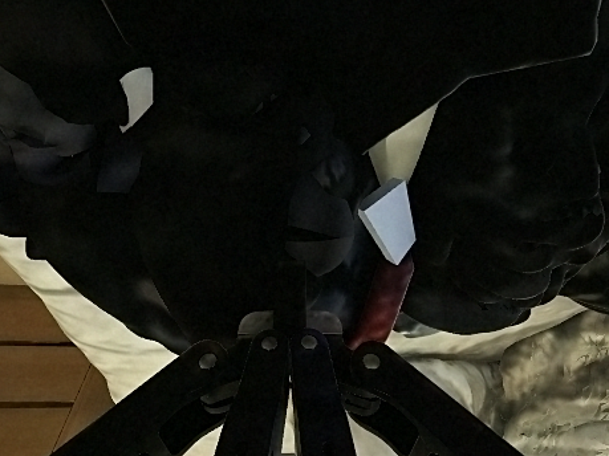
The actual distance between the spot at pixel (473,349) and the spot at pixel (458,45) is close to 0.633 m.
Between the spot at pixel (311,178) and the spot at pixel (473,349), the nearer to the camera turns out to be the spot at pixel (311,178).
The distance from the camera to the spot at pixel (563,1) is 0.116 m.
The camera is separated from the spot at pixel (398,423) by 0.090 m.
